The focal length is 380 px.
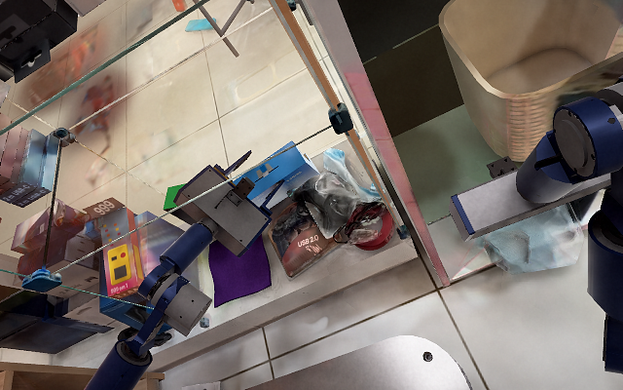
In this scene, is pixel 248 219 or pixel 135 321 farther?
pixel 135 321

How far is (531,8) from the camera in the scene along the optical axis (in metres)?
0.568

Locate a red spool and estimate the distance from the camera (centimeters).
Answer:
[384,231], 78.7 centimeters

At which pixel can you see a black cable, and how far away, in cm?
(357,221), 80.0 cm

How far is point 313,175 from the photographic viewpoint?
3.023ft

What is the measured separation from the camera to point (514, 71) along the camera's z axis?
0.623m

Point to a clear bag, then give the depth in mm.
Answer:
(342, 199), 822 mm

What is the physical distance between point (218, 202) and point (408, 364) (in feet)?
1.292

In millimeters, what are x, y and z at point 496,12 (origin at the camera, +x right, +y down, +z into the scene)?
(277, -273, 563)

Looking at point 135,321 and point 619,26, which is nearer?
point 619,26

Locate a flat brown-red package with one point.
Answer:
[304,248]

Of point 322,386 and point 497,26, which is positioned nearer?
point 322,386

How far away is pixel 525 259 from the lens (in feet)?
2.467

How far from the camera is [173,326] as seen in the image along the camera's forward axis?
556 millimetres

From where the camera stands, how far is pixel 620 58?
0.404m

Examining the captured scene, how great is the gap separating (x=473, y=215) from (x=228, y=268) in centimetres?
67.9

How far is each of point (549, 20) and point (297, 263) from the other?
2.072ft

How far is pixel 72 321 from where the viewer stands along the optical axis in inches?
35.53

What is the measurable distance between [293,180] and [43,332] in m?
0.726

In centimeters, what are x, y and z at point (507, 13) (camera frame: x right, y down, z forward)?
(29.5, -27.3, 56.7)

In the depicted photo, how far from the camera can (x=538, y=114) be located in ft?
1.487
